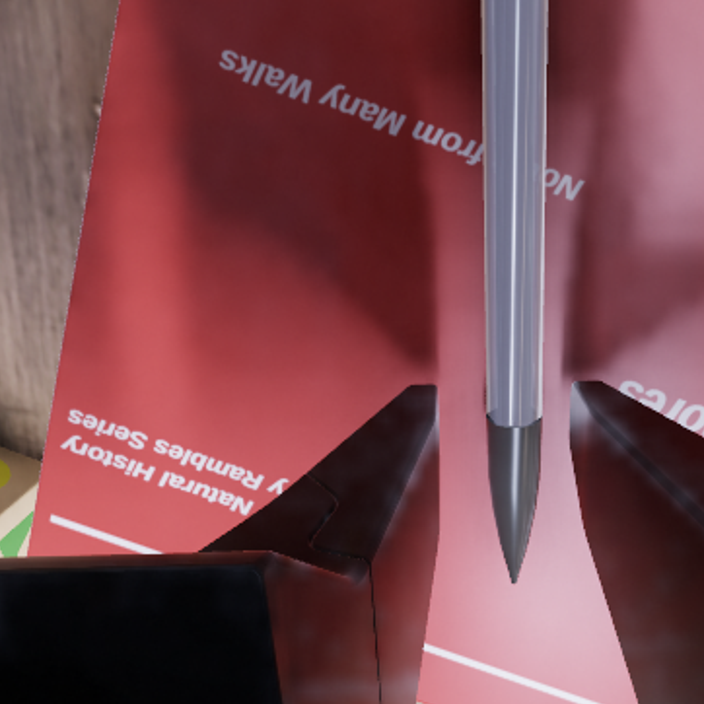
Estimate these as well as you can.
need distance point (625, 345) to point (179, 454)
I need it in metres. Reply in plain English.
Point (625, 345) and point (179, 454) are 0.08 m apart.
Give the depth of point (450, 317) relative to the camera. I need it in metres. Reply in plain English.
Looking through the camera, point (450, 317) is about 0.12 m away.
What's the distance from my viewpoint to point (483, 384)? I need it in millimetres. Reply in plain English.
Relative to the camera, point (483, 384) sits at a depth of 121 mm.
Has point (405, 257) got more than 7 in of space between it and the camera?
no
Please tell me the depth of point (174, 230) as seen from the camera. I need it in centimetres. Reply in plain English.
Seen from the camera, point (174, 230) lies at a depth of 12 cm.
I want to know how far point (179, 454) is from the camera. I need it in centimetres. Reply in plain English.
Seen from the camera, point (179, 454) lies at a depth of 14 cm.
